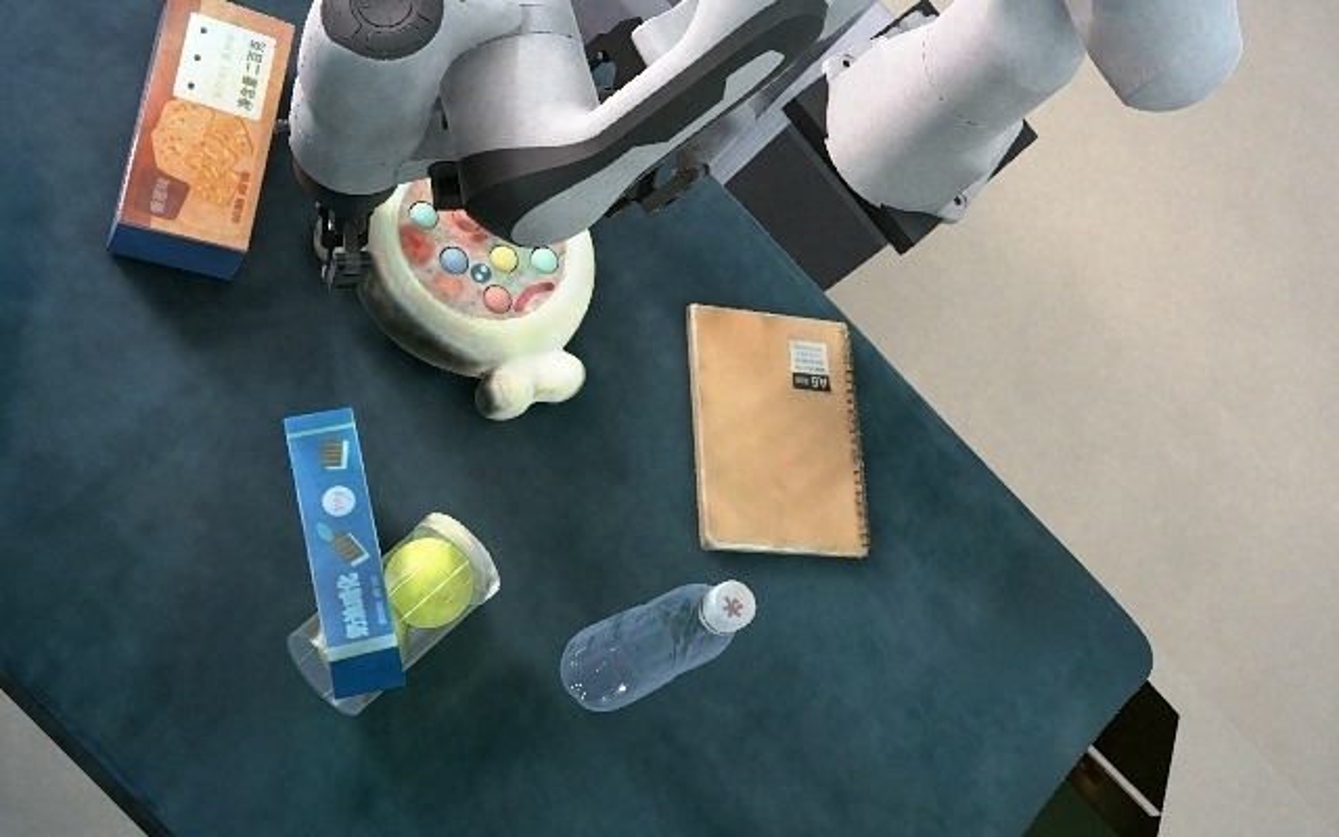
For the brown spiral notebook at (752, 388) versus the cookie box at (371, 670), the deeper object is the brown spiral notebook.
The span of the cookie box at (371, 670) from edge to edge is 0.05 m.
